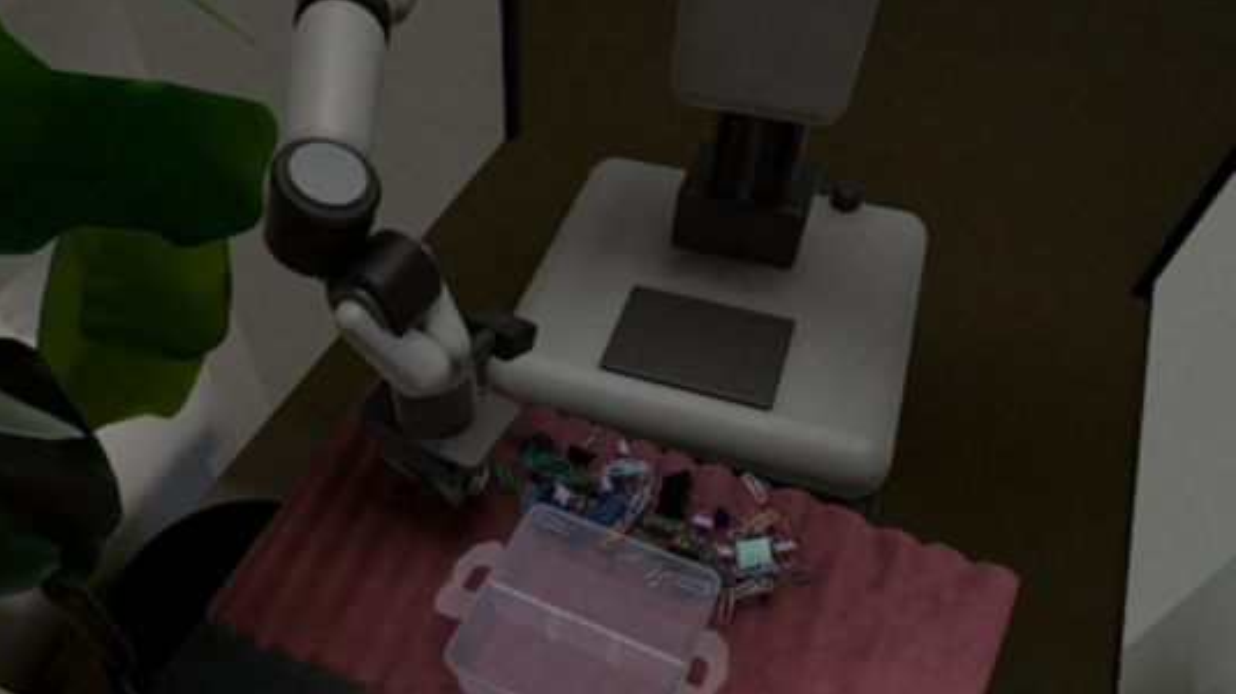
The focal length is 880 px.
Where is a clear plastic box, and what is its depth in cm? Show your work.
Location: (596, 597)
Endpoints: (444, 581), (721, 692)
Size in pixels = √((721 - 444)² + (692 - 581)²) = 298 px
Physical size ≈ 19.6 cm
Depth = focal length × physical size / size in pixels = 880 × 19.6 / 298 = 57.9 cm
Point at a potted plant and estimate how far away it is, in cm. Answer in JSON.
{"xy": [10, 429], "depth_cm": 26.1}
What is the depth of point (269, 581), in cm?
66.6
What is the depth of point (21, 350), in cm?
44.5
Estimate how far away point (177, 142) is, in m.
0.336
